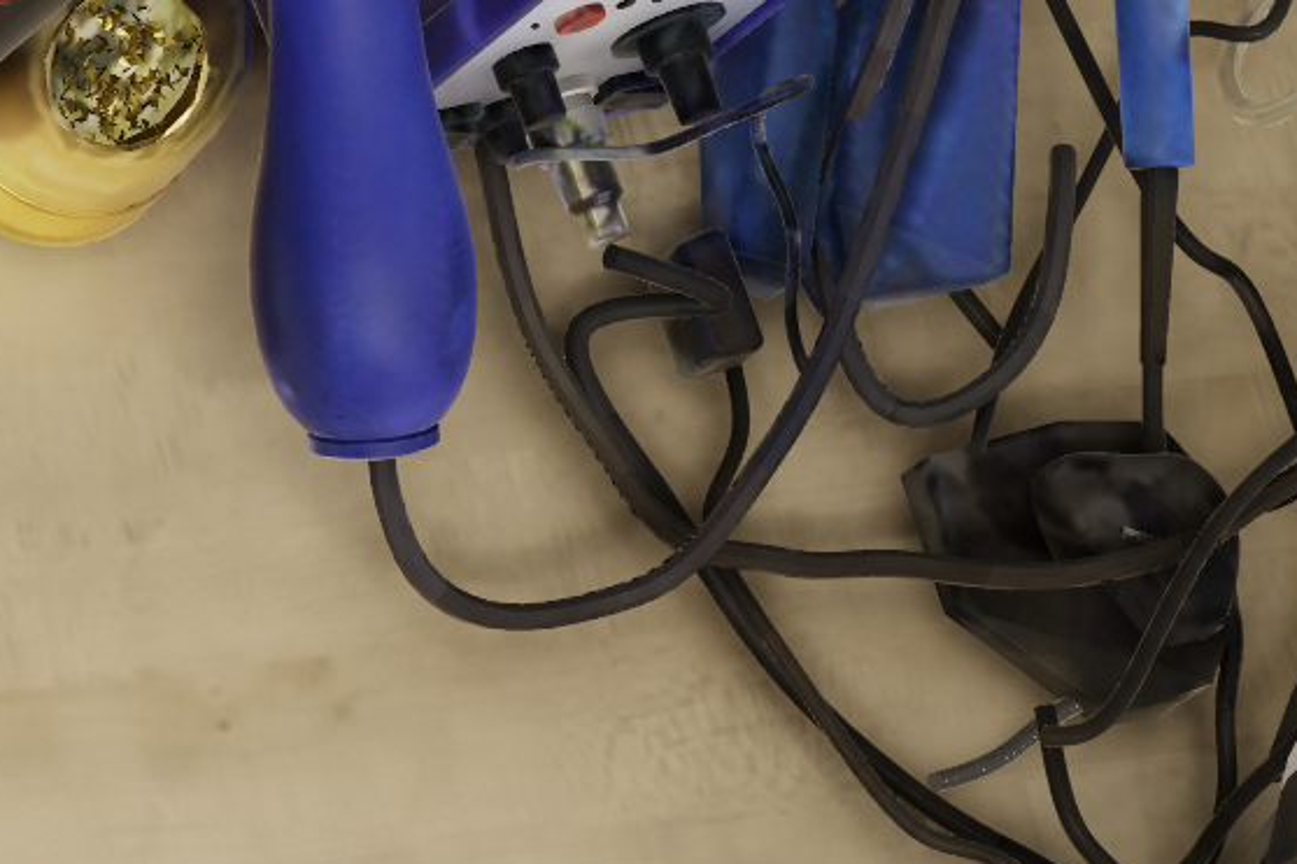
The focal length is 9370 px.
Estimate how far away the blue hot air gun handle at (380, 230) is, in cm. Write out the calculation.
True size ≈ 4.7 cm
Endpoints: (249, 230), (470, 230)
Size in the image = 470 − 249 = 221 px
Depth = focal length × true size / size in the image = 9370 × 4.7 / 221 = 199.3 cm
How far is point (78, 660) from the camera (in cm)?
202.4
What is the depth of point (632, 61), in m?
2.097
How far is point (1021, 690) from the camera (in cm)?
214.2
